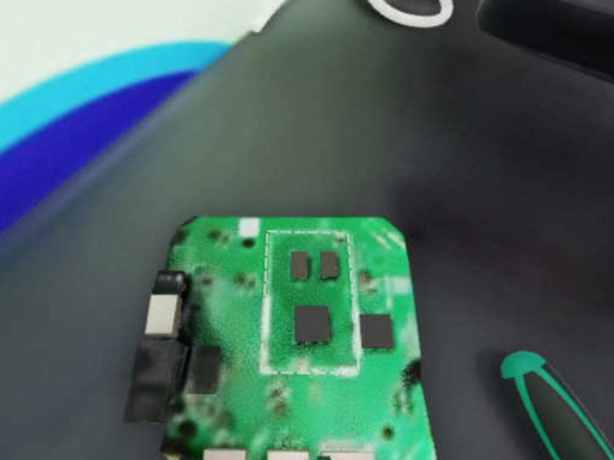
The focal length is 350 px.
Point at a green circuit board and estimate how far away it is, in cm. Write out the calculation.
Pixel: (286, 321)
Edge pixels: (134, 361), (421, 361)
Size in pixels = 421 - 134 = 287 px
Physical size ≈ 10.3 cm
Depth = focal length × physical size / size in pixels = 350 × 10.3 / 287 = 12.6 cm
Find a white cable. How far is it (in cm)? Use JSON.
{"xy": [274, 2], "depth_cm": 23.2}
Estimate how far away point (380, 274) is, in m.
0.144
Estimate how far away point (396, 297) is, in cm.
14.0
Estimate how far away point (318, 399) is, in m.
0.124
